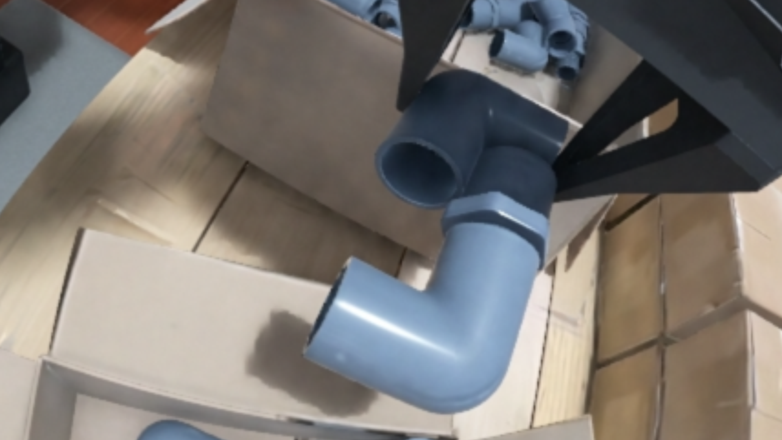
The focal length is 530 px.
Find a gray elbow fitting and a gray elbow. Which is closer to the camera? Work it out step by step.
Gray elbow fitting: at (422, 163), depth ≈ 16.0 cm
Gray elbow: at (560, 42), depth ≈ 42.3 cm
Compare the depths: 16.0 < 42.3
Closer: gray elbow fitting
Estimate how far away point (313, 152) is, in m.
0.248
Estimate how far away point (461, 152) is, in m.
0.138
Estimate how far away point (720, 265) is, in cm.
24.7
